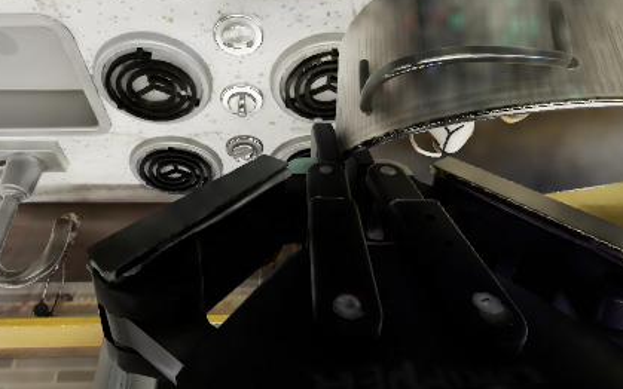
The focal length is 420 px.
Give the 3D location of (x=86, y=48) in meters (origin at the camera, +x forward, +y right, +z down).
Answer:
(0.426, -0.244, -0.159)

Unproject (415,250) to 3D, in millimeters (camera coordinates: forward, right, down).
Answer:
(97, 22, 12)

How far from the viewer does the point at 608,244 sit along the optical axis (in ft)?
0.332

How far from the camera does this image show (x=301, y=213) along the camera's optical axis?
125mm

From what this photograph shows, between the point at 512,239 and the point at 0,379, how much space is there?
62.5cm

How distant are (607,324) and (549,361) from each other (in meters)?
0.025

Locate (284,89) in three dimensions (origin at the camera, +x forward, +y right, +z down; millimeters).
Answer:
(478, -34, -122)

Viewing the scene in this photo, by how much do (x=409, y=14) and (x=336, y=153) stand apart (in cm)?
5.0

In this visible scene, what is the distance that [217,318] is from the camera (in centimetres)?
44.9

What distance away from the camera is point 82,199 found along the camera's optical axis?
67.0cm

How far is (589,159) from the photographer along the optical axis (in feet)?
0.663

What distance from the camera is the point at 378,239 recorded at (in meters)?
0.138

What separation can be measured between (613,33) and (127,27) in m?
0.421

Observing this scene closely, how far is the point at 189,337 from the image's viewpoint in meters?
0.084

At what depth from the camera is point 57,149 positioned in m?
0.547

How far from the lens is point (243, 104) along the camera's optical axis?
1.609 feet
